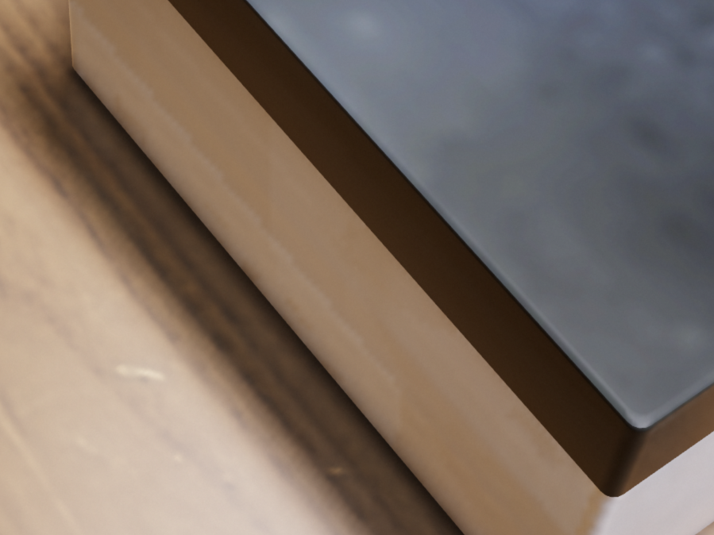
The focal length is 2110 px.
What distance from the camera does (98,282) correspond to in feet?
1.363

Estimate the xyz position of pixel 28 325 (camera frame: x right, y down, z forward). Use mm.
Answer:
(-64, 11, 409)

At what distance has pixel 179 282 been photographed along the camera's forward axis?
1.368 feet

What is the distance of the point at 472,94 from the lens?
1.118 feet

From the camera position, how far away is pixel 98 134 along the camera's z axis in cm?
43.4

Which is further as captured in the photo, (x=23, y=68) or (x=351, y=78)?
(x=23, y=68)

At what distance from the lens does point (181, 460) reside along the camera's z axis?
1.300ft

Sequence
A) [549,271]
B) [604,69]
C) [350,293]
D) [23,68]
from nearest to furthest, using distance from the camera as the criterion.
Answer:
[549,271] < [604,69] < [350,293] < [23,68]

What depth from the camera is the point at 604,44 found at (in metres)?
0.348

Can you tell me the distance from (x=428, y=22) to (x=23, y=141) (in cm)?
11.7

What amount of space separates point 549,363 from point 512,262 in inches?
0.66

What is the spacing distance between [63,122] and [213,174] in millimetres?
46

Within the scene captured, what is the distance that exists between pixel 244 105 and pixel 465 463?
7.5 centimetres

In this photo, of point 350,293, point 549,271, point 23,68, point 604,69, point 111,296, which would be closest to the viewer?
point 549,271

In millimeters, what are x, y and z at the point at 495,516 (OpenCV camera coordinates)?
(25, 44, 375)

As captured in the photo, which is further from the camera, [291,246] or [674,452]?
[291,246]

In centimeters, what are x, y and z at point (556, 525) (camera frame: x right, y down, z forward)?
(3.4, 4.3, 35.4)

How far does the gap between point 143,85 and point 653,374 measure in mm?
139

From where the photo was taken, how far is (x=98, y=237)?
42.1 centimetres

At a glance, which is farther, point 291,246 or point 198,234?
point 198,234

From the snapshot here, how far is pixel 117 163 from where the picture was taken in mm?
431

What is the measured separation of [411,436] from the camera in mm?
389

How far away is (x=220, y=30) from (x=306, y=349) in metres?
0.076
